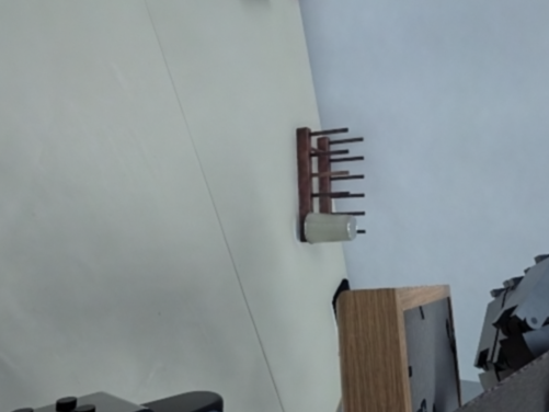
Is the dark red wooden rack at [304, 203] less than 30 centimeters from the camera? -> nope
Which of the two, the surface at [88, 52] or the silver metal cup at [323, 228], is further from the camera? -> The silver metal cup at [323, 228] is the farther one.
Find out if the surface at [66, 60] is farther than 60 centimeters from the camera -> nope
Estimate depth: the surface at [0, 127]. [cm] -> Around 28.7 centimeters.
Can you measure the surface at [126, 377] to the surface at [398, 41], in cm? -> approx 68.1 centimeters
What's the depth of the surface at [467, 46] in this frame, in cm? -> 62.1 centimeters or so.
